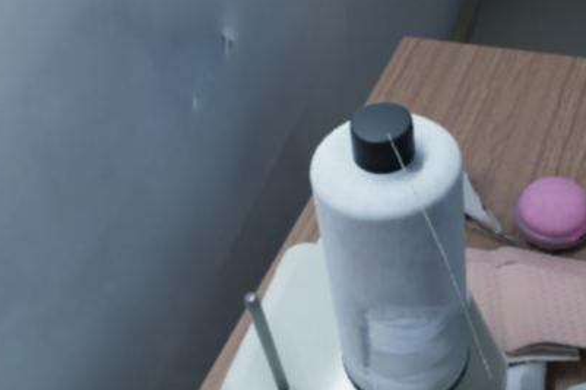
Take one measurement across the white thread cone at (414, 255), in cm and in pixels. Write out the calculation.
Actual span ≈ 4.5 cm
Endpoints: (324, 259), (465, 253)
Span in the image = sqrt((465 - 324)^2 + (259 - 253)^2) = 141 px
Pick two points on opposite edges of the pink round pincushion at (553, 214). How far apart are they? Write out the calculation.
Actual span ≈ 6.2 cm
Endpoints: (553, 176), (553, 248)
Span in the image = 248 - 176 = 72 px
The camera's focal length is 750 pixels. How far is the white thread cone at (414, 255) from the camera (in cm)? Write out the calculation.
Depth = focal length * actual span / span in the image = 750 * 4.5 / 141 = 23.9 cm
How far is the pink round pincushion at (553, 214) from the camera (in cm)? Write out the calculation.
Depth = focal length * actual span / span in the image = 750 * 6.2 / 72 = 64.6 cm
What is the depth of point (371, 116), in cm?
21.4
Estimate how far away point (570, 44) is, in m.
1.964
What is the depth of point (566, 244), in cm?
63.1
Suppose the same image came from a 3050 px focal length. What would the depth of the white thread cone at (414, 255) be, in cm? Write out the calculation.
Depth = focal length * actual span / span in the image = 3050 * 4.5 / 141 = 97.3 cm
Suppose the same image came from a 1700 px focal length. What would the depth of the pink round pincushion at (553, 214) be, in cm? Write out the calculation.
Depth = focal length * actual span / span in the image = 1700 * 6.2 / 72 = 146.4 cm
